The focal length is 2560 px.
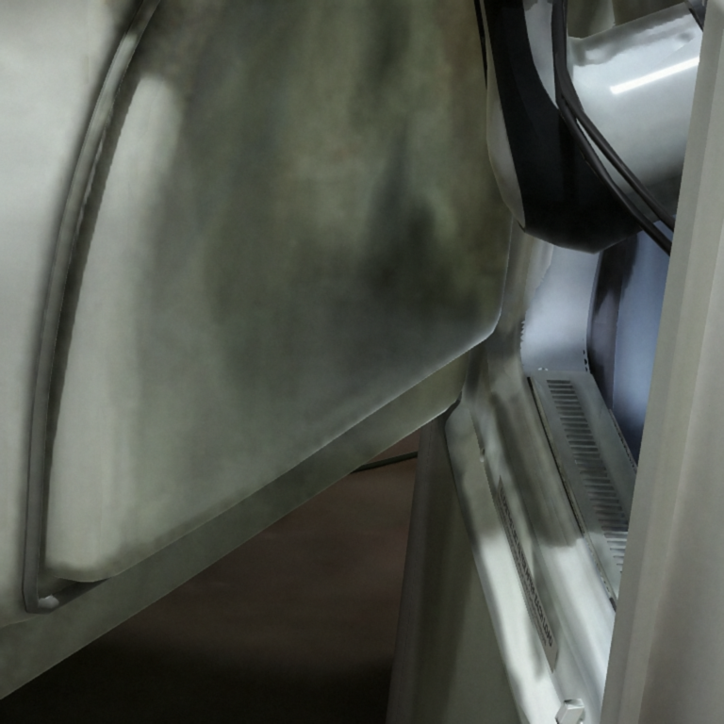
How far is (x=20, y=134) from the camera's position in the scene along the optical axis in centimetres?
110.6

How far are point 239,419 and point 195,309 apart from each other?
0.085 m

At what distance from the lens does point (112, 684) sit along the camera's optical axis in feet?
6.849

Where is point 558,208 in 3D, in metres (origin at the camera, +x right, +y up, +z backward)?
(0.092, 0.072, -1.206)

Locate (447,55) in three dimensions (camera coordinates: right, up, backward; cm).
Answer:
(4.5, 16.3, -136.3)

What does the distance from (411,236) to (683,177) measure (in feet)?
1.273

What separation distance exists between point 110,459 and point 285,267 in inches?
5.96

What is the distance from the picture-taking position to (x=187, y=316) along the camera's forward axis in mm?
1192

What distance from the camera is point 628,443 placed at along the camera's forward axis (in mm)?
1665

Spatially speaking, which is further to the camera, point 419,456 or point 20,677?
point 419,456

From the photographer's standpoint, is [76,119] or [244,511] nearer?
[76,119]

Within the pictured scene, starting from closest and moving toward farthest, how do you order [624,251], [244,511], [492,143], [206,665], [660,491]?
[660,491] → [492,143] → [244,511] → [624,251] → [206,665]

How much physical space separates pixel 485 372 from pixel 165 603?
27.09 inches

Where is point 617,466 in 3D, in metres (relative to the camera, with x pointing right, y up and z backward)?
(0.143, -0.058, -1.434)

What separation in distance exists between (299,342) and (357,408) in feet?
0.315

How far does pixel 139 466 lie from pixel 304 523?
122.8cm

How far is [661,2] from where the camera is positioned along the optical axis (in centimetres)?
127.6

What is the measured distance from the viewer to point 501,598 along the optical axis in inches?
55.56

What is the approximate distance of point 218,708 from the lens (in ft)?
6.785

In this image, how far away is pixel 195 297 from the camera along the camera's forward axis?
3.918 feet

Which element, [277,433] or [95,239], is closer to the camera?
[95,239]

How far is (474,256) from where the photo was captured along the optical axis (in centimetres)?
147.7

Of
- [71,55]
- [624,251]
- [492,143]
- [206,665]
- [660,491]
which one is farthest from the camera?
[206,665]
